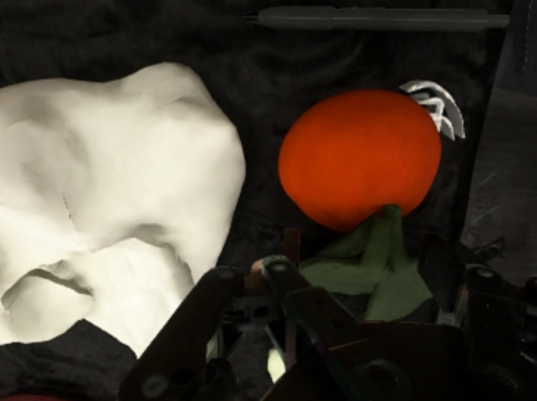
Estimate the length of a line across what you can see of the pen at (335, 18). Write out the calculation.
Physical span ≈ 14.3 cm
Edge pixels: (240, 18), (509, 20)
Apparent span = √((509 − 240)² + (20 − 18)²) = 269 px
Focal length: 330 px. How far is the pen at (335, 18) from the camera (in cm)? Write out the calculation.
Distance = focal length × physical span / apparent span = 330 × 14.3 / 269 = 17.5 cm
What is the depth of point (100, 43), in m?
0.187
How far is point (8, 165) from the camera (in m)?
0.147
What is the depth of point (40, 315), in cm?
22.8
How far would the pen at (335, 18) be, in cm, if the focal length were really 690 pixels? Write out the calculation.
Distance = focal length × physical span / apparent span = 690 × 14.3 / 269 = 36.7 cm
